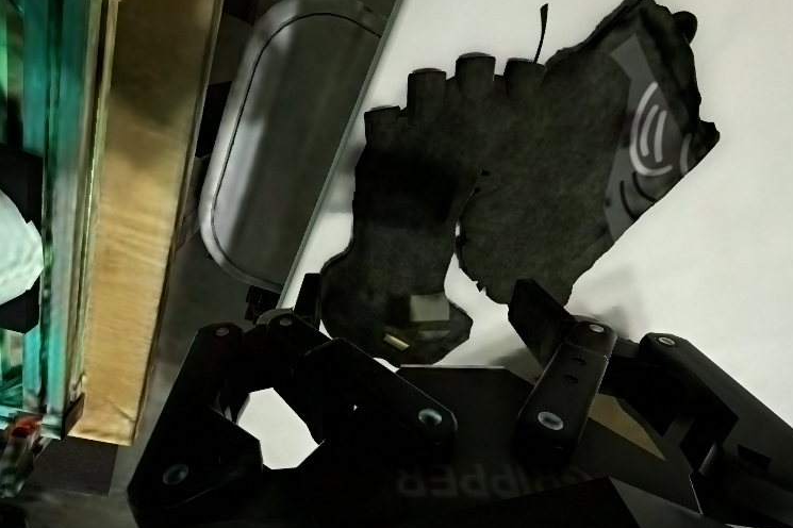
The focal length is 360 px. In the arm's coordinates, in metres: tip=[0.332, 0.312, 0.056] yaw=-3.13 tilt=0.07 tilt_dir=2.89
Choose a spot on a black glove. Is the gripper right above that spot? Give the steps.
Black glove: pixel (431, 135)
Spot straight below the gripper: (394, 242)
Offset right in the picture ≈ 0.017 m
Offset up in the picture ≈ 0.060 m
Picture right, in the arm's axes = (cos(yaw), sin(yaw)) = (cos(-3.13), sin(-3.13)) = (-1.000, -0.012)
Picture up, in the arm's axes = (-sin(yaw), cos(yaw)) = (0.012, -1.000)
Move = offset right * picture right + offset up * picture up = 0.017 * (-1.000, -0.012) + 0.060 * (0.012, -1.000) = (-0.016, -0.060) m
Goal = tip + move = (0.332, 0.312) + (-0.016, -0.060) = (0.316, 0.252) m
Length of the move = sqrt((-0.016)^2 + (-0.060)^2) = 0.062 m
Lined up (within 0.02 m)? 0.062 >= 0.02, so no
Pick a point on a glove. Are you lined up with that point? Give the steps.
Glove: pixel (599, 165)
Spot straight below the gripper: (394, 242)
Offset right in the picture ≈ 0.118 m
Offset up in the picture ≈ 0.047 m
Picture right, in the arm's axes = (cos(yaw), sin(yaw)) = (cos(-3.13), sin(-3.13)) = (-1.000, -0.012)
Picture up, in the arm's axes = (-sin(yaw), cos(yaw)) = (0.012, -1.000)
Move = offset right * picture right + offset up * picture up = 0.118 * (-1.000, -0.012) + 0.047 * (0.012, -1.000) = (-0.117, -0.048) m
Goal = tip + move = (0.332, 0.312) + (-0.117, -0.048) = (0.215, 0.264) m
Length of the move = sqrt((-0.117)^2 + (-0.048)^2) = 0.126 m
Lined up (within 0.02 m)? 0.126 >= 0.02, so no
